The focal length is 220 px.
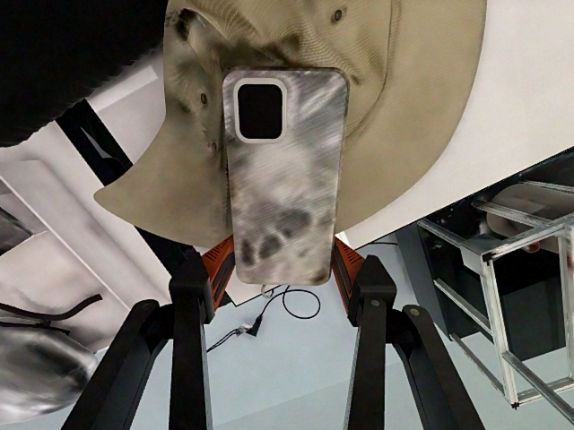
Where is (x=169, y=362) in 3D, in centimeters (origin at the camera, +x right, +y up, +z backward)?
(-68.6, -85.8, -130.2)

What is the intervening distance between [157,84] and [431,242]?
2.812 feet

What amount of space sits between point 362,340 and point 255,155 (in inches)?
4.91

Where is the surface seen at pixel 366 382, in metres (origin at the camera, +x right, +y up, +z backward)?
(0.030, -0.064, -0.085)

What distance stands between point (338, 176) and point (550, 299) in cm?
86.5

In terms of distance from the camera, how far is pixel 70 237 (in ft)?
0.81

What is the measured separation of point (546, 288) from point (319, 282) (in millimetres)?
800

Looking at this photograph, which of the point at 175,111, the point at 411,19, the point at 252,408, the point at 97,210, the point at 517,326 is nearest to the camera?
the point at 175,111

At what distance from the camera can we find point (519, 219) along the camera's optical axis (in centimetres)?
58.5

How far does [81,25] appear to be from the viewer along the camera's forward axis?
0.14 metres

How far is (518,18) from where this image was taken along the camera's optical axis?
18.6 cm

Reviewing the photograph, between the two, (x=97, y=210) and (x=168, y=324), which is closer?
(x=168, y=324)

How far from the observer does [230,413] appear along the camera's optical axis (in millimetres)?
1447

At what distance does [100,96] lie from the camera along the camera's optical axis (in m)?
0.19

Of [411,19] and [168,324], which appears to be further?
[411,19]

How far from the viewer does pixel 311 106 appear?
0.468ft

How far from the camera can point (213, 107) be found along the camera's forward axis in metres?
0.16

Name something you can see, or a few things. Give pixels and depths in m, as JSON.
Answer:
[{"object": "smartphone", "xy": [293, 167], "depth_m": 0.157}]
